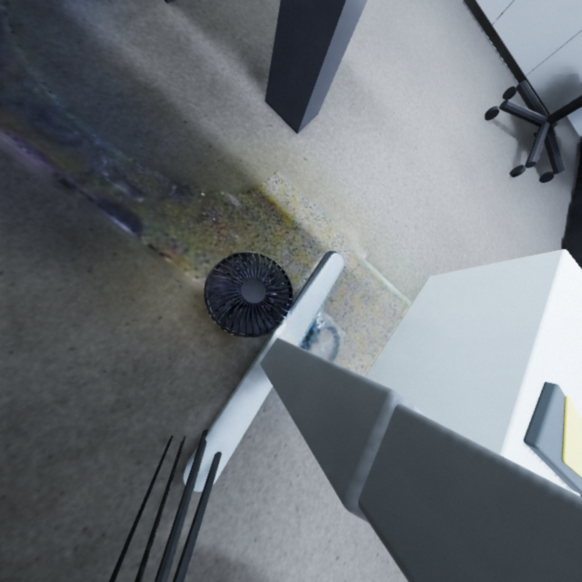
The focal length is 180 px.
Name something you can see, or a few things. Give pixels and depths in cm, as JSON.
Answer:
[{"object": "black round disc", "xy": [256, 294], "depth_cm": 40.9}]

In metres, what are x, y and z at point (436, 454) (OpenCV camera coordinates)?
(0.078, 0.088, 0.096)

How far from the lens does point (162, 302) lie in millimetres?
425

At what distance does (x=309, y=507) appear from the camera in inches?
18.45

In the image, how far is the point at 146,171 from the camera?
45.1cm

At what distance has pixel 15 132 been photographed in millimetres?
381

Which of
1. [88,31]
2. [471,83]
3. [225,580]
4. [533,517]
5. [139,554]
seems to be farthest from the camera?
[471,83]

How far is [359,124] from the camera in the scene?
716 mm

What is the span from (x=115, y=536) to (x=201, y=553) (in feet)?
0.58

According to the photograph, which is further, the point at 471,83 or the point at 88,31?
the point at 471,83

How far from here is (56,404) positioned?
34.8 centimetres

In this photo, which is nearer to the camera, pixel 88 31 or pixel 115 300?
pixel 115 300

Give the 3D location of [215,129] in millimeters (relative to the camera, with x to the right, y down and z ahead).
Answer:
(-222, -472, 523)

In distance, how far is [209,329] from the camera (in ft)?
1.47

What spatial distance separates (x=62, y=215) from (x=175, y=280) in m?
0.26

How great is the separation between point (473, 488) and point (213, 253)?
1.723 ft

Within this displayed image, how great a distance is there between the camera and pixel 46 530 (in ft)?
1.06

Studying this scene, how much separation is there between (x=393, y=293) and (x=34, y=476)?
3.165ft
